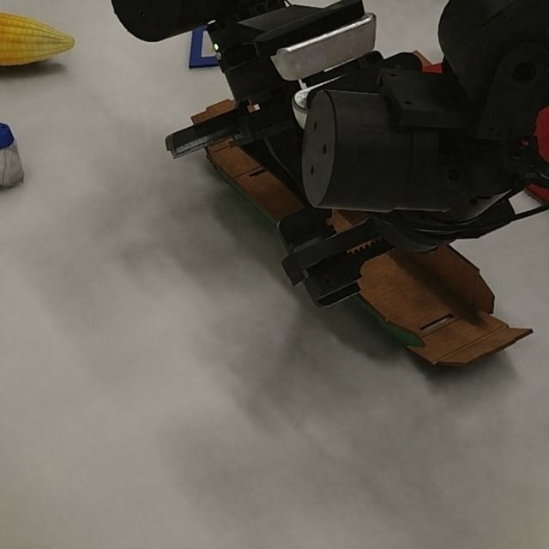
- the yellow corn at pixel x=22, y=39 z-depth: 115.1 cm.
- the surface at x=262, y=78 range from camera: 91.8 cm.
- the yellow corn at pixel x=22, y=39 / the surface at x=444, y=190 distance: 55.3 cm.
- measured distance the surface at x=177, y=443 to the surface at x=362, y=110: 23.9 cm.
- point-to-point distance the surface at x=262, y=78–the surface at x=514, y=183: 24.5 cm.
